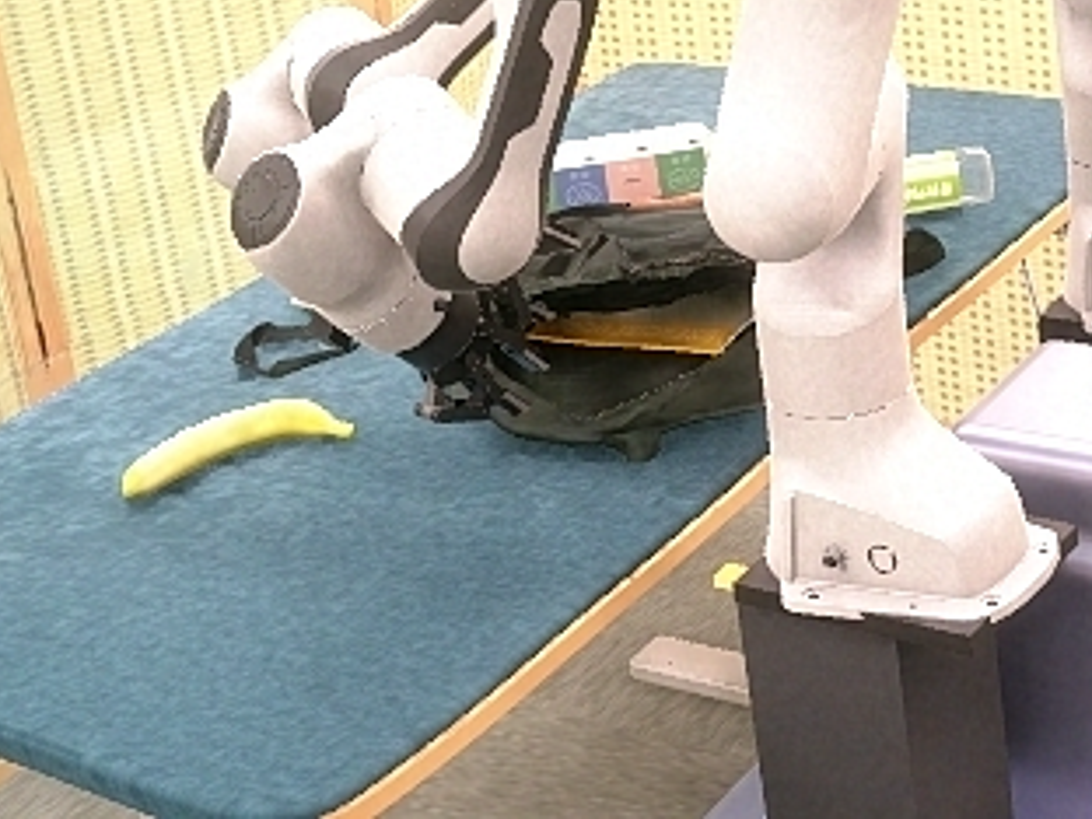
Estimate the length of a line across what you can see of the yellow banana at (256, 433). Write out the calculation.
Real size ≈ 17.8 cm
Edges: (129, 470), (328, 413)
Size in pixels = sqrt((328 - 129)^2 + (470 - 413)^2) = 207 px
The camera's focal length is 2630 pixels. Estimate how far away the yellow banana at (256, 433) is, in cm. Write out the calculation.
Distance from the camera = focal length * real size / size in pixels = 2630 * 17.8 / 207 = 226.2 cm
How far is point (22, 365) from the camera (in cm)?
307.5
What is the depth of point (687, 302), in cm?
246.4
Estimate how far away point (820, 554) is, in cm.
193.0
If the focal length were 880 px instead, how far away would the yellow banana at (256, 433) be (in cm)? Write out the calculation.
Distance from the camera = focal length * real size / size in pixels = 880 * 17.8 / 207 = 75.7 cm
